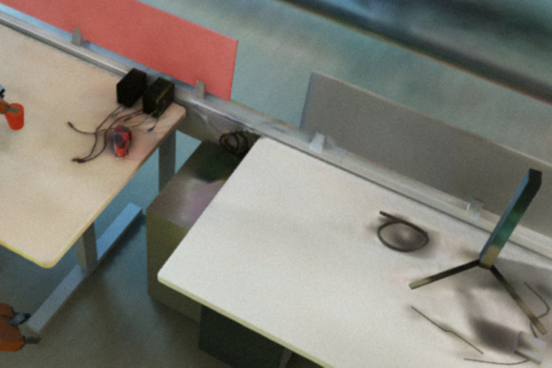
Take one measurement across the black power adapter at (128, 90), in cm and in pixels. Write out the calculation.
Actual size ≈ 16.3 cm
Opposite edges: (117, 102), (145, 73)
Size in the image = √((145 − 117)² + (102 − 73)²) = 40 px
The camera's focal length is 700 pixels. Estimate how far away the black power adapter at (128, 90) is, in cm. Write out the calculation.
Distance = focal length × actual size / size in the image = 700 × 16.3 / 40 = 285.2 cm
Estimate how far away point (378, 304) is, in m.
2.29
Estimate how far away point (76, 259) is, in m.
3.21
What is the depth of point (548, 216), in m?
2.40
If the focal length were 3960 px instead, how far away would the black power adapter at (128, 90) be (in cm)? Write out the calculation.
Distance = focal length × actual size / size in the image = 3960 × 16.3 / 40 = 1613.7 cm
